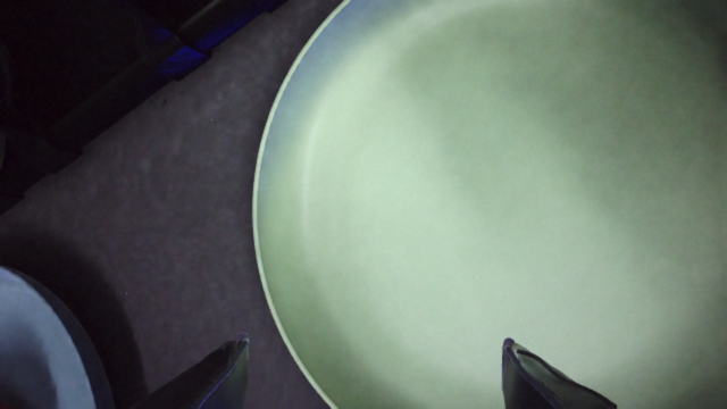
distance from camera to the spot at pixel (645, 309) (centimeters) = 20.2
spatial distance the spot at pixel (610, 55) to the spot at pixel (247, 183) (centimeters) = 16.2
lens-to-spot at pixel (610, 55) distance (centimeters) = 21.0
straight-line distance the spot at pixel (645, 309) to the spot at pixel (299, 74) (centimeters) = 15.4
